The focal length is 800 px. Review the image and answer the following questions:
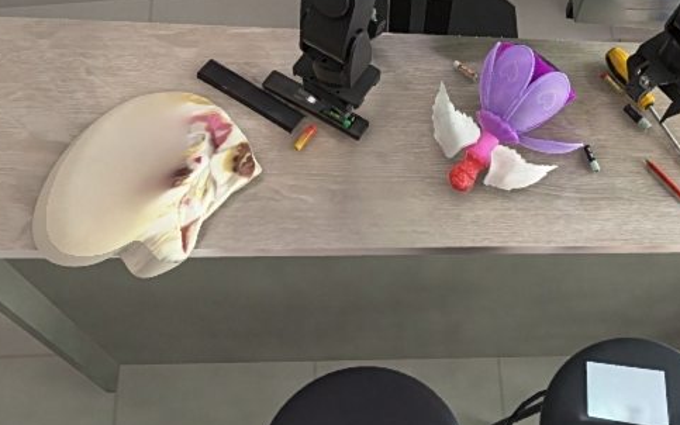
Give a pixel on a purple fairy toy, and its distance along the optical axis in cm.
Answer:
[527,80], 107.8 cm

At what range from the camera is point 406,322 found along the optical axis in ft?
5.900

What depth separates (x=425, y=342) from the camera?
6.385 feet

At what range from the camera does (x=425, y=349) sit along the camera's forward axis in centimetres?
200.5

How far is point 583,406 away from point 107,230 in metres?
0.795

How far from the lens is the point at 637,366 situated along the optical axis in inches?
52.27

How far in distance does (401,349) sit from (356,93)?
42.05 inches

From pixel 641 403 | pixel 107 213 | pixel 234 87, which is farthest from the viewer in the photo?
pixel 641 403

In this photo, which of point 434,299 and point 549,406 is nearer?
point 549,406

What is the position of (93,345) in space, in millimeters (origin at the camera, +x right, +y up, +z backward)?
(-547, -302, -1913)

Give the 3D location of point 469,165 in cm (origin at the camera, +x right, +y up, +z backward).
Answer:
(18.3, 6.7, -112.4)

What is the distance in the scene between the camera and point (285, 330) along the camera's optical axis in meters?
1.843

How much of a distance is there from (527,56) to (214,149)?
44.8 cm

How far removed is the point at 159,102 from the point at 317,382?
50.9cm

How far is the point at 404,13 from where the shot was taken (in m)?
1.891

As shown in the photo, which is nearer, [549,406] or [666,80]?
[666,80]

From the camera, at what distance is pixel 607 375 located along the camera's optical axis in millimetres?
1320

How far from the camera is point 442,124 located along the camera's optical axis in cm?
112.4
